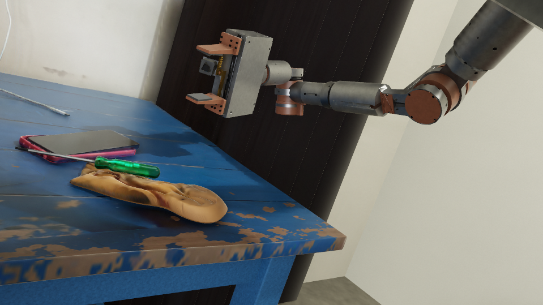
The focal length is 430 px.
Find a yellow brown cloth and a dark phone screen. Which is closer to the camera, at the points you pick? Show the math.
Yellow brown cloth: pixel (188, 206), depth ≈ 53.8 cm
Dark phone screen: pixel (106, 137), depth ≈ 71.5 cm
Comparison: 53.8 < 71.5
Closer to the camera: yellow brown cloth
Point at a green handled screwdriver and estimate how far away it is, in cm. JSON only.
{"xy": [115, 163], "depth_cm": 60.1}
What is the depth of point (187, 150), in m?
0.869
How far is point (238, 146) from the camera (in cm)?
139.1
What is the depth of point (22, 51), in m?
1.022
